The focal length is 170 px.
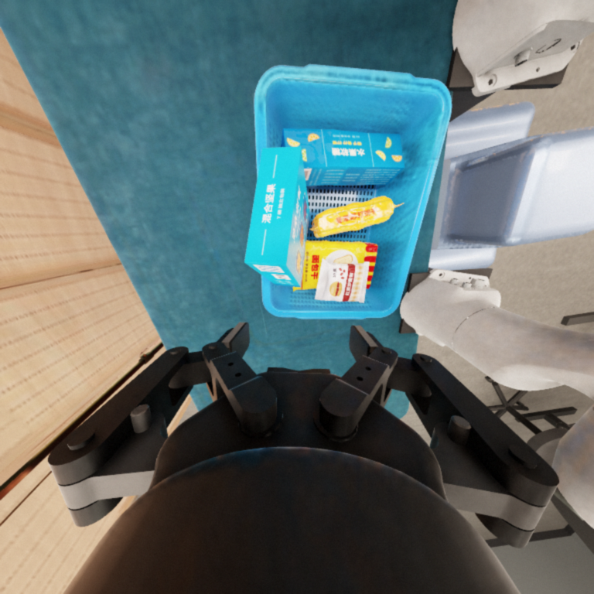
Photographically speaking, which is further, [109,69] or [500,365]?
[109,69]

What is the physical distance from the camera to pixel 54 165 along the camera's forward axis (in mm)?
625

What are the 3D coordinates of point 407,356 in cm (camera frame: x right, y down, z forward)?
(33.6, 18.2, 52.9)

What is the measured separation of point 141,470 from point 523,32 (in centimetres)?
56.9

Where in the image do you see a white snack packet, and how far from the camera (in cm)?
(347,286), 33.5 cm

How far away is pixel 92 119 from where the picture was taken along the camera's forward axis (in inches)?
11.77

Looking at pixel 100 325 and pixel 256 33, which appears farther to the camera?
pixel 100 325

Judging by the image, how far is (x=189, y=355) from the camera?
0.336 feet

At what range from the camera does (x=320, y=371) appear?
0.281ft

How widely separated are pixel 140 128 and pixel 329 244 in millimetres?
393

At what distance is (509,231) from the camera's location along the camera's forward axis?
0.391 metres

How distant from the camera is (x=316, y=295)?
36.4 cm

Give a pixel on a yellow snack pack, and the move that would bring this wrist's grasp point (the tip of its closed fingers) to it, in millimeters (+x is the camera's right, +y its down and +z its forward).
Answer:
(333,221), offset (59, -155, 136)

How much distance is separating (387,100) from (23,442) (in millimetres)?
1196

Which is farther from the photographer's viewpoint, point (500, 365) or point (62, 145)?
point (62, 145)

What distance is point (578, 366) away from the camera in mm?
190

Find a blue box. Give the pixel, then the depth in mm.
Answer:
(278, 233), 207 mm

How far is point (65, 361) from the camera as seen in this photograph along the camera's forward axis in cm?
62.0

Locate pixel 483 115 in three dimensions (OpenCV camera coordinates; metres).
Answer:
(0.642, -0.626, 0.602)

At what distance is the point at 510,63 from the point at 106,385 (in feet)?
4.821
